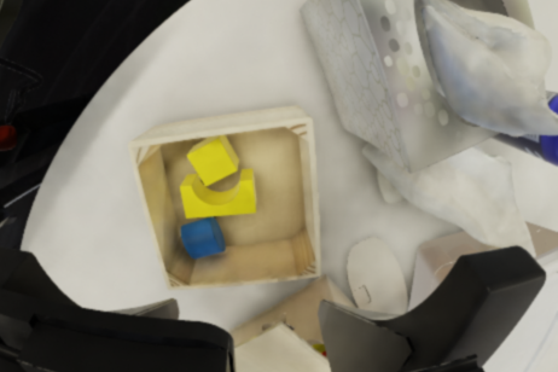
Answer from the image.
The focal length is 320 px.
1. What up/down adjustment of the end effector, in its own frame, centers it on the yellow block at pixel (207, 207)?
down by 0.011 m
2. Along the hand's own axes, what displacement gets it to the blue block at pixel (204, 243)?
left by 0.040 m, down by 0.048 m and forward by 0.111 m
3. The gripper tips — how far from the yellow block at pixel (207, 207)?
0.120 m
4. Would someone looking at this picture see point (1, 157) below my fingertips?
no
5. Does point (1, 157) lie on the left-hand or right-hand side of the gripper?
left
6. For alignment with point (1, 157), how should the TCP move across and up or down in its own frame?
left by 0.370 m and down by 0.017 m
